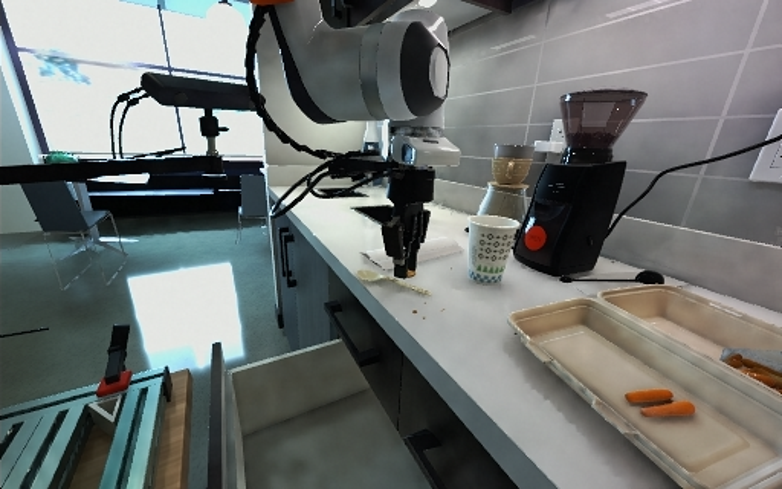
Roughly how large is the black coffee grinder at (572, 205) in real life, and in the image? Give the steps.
True size ≈ 24.7 cm
Edge pixels: (547, 274), (593, 148)
Apparent size = √((593 - 547)² + (274 - 148)²) = 134 px
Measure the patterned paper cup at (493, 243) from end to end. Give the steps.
True size ≈ 13.4 cm
Edge pixels: (493, 215), (493, 285)
Apparent size = 285 - 215 = 70 px
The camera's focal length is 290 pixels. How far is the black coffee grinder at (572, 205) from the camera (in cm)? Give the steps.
Depth = focal length · true size / apparent size = 290 · 24.7 / 134 = 53.5 cm
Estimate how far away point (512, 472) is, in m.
0.26
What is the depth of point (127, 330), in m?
0.42
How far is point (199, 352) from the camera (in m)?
1.57
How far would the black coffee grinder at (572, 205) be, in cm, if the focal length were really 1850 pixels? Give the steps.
Depth = focal length · true size / apparent size = 1850 · 24.7 / 134 = 341.0 cm
